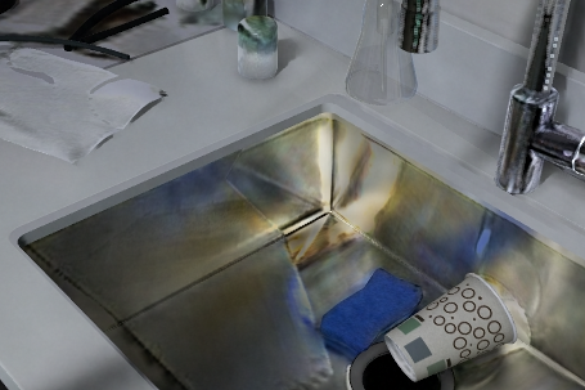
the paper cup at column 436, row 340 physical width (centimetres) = 7.5
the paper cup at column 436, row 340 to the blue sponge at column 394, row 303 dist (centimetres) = 12.1
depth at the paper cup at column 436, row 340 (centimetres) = 88.8
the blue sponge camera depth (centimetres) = 99.6
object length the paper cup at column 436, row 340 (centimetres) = 13.7
